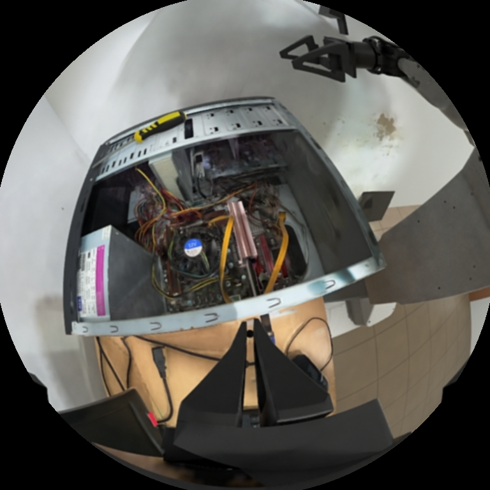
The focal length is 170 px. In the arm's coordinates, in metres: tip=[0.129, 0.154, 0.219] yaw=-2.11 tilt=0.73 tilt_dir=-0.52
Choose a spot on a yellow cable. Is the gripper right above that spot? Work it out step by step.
Yellow cable: pixel (226, 243)
Where the gripper would land: (248, 313)
Gap right in the picture ≈ -0.029 m
Gap up in the picture ≈ 0.095 m
Picture right, in the arm's axes = (cos(yaw), sin(yaw)) = (cos(-2.11), sin(-2.11)) = (-0.513, -0.858)
Picture up, in the arm's axes = (-sin(yaw), cos(yaw)) = (0.858, -0.513)
Move = gap right × picture right + gap up × picture up = -0.029 × (-0.513, -0.858) + 0.095 × (0.858, -0.513) = (0.096, -0.024) m
Target = tip + move = (0.129, 0.154) + (0.096, -0.024) = (0.225, 0.130) m
Length of the move = √(0.096² + (-0.024)²) = 0.099 m
Lined up (within 0.02 m)? 0.099 ≥ 0.02, so no
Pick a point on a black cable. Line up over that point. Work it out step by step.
Black cable: pixel (199, 356)
Where the gripper would land: (248, 313)
Gap right in the picture ≈ -0.085 m
Gap up in the picture ≈ -0.081 m
Picture right, in the arm's axes = (cos(yaw), sin(yaw)) = (cos(-2.11), sin(-2.11)) = (-0.513, -0.858)
Picture up, in the arm's axes = (-sin(yaw), cos(yaw)) = (0.858, -0.513)
Move = gap right × picture right + gap up × picture up = -0.085 × (-0.513, -0.858) + (-0.081) × (0.858, -0.513) = (-0.026, 0.114) m
Target = tip + move = (0.129, 0.154) + (-0.026, 0.114) = (0.103, 0.268) m
Length of the move = √((-0.026)² + 0.114²) = 0.117 m
Lined up before moving (within 0.02 m)? 0.117 ≥ 0.02, so no
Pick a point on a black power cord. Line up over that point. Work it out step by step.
Black power cord: pixel (162, 362)
Where the gripper would land: (248, 313)
Gap right in the picture ≈ -0.159 m
Gap up in the picture ≈ -0.106 m
Picture right, in the arm's axes = (cos(yaw), sin(yaw)) = (cos(-2.11), sin(-2.11)) = (-0.513, -0.858)
Picture up, in the arm's axes = (-sin(yaw), cos(yaw)) = (0.858, -0.513)
Move = gap right × picture right + gap up × picture up = -0.159 × (-0.513, -0.858) + (-0.106) × (0.858, -0.513) = (-0.009, 0.191) m
Target = tip + move = (0.129, 0.154) + (-0.009, 0.191) = (0.120, 0.345) m
Length of the move = √((-0.009)² + 0.191²) = 0.191 m
Lined up before moving (within 0.02 m)? 0.191 ≥ 0.02, so no
